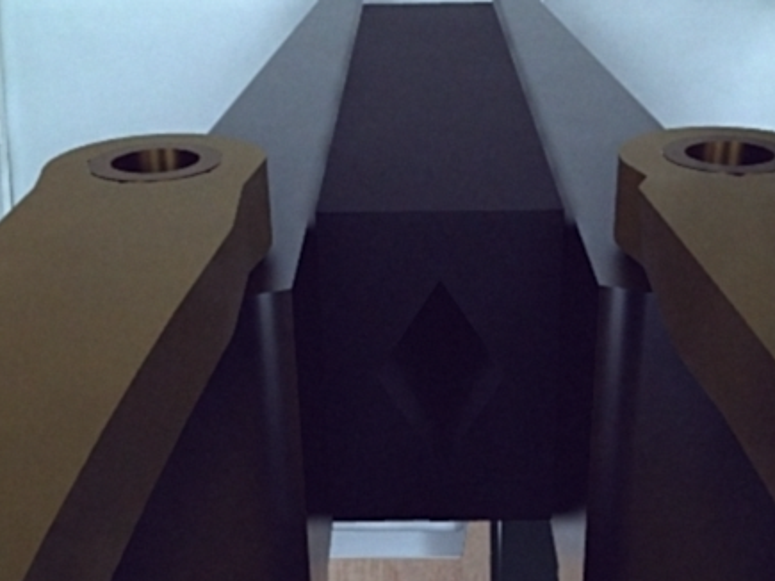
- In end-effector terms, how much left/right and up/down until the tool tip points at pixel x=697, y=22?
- right: 2.9 cm, then up: 0.7 cm
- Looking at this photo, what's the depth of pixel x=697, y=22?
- about 13.0 cm
